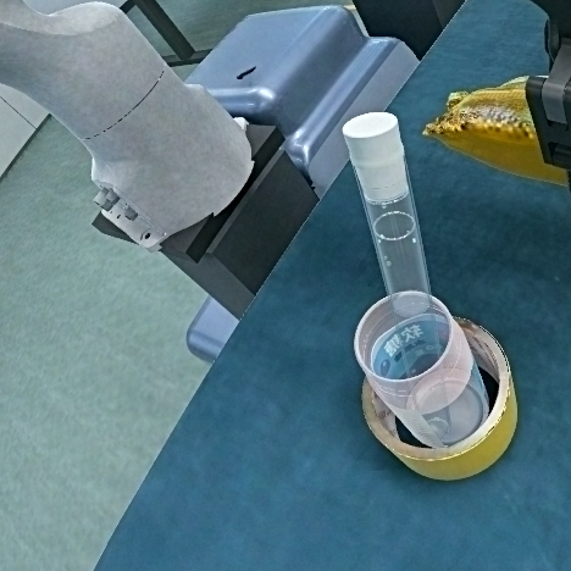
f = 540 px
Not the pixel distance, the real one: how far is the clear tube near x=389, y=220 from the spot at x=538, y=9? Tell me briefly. Somewhere around 503 millimetres.
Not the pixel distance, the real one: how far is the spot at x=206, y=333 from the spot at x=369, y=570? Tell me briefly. Somewhere around 839 millimetres.
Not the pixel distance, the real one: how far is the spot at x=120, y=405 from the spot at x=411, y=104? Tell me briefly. Somewhere around 1344 millimetres.
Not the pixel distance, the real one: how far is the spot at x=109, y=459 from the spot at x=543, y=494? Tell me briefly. Somewhere around 1438 millimetres.
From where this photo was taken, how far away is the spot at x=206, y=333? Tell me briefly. 1109 millimetres.
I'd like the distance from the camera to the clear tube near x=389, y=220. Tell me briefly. Depth: 210 millimetres.
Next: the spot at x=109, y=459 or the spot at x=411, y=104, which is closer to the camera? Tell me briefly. The spot at x=411, y=104, it seems.
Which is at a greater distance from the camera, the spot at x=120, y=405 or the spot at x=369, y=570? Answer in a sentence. That would be the spot at x=120, y=405.
